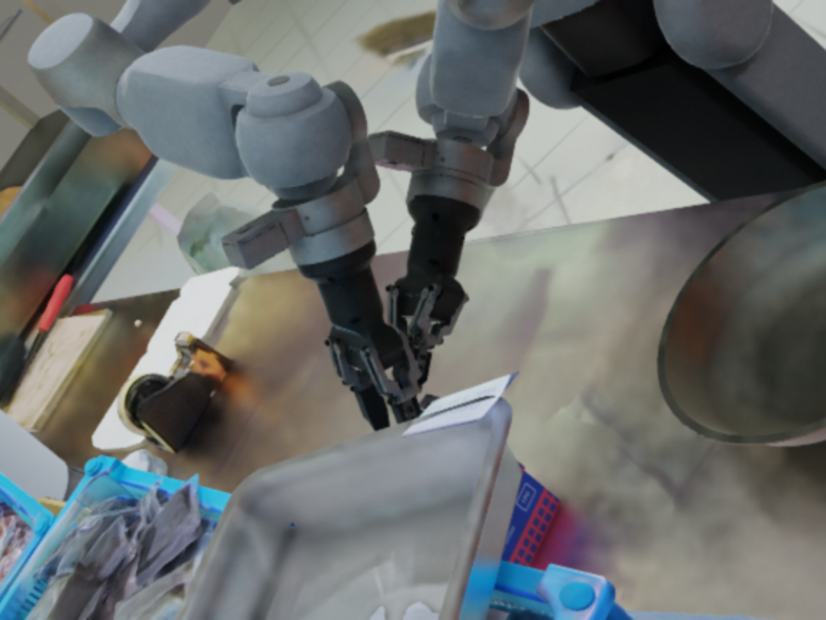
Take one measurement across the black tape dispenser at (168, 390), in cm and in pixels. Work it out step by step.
Real size ≈ 15.7 cm
Endpoints: (139, 434), (202, 341)
Size in pixels = √((202 − 139)² + (434 − 341)²) = 112 px
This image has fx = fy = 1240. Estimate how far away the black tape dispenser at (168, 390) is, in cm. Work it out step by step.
Depth = focal length × real size ÷ size in pixels = 1240 × 15.7 ÷ 112 = 173.8 cm
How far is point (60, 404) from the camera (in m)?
2.223
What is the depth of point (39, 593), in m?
1.007
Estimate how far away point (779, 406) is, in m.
0.975
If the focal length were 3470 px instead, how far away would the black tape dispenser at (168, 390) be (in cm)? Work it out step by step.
Depth = focal length × real size ÷ size in pixels = 3470 × 15.7 ÷ 112 = 486.4 cm
